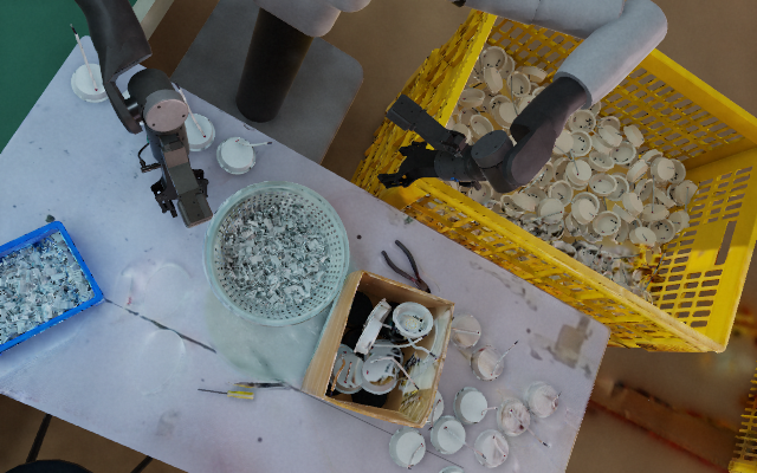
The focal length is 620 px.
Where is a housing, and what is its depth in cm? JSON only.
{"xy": [541, 394], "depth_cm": 128.7}
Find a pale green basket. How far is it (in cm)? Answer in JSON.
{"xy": [228, 300], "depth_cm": 105.3}
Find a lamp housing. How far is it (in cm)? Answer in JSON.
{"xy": [461, 323], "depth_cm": 125.8}
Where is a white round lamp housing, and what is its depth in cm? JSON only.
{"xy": [230, 157], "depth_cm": 116.6}
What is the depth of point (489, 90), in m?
1.661
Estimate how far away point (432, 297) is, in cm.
110.2
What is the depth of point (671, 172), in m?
1.735
